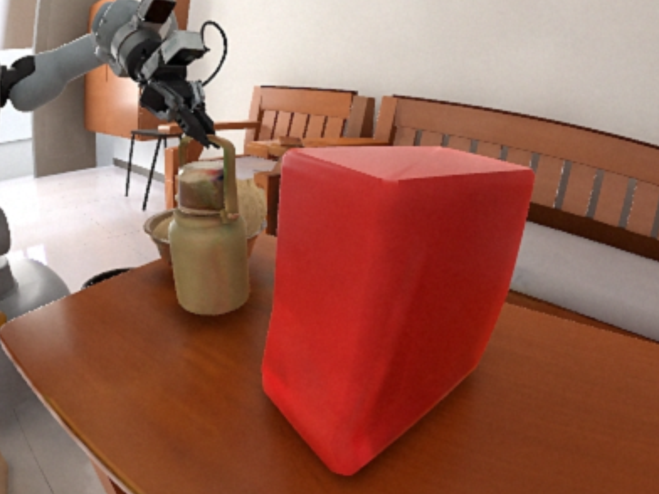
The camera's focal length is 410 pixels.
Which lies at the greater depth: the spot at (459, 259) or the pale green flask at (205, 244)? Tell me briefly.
I think the pale green flask at (205, 244).
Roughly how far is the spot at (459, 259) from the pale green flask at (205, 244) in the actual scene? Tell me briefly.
It's about 29.9 cm.
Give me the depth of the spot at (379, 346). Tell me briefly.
Roughly 27.5 cm.
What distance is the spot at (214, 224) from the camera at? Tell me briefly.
Close to 47.8 cm.
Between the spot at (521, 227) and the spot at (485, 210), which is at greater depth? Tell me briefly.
That's the spot at (521, 227).
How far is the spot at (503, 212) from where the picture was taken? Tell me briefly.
The spot at (503, 212) sits about 33.8 cm away.
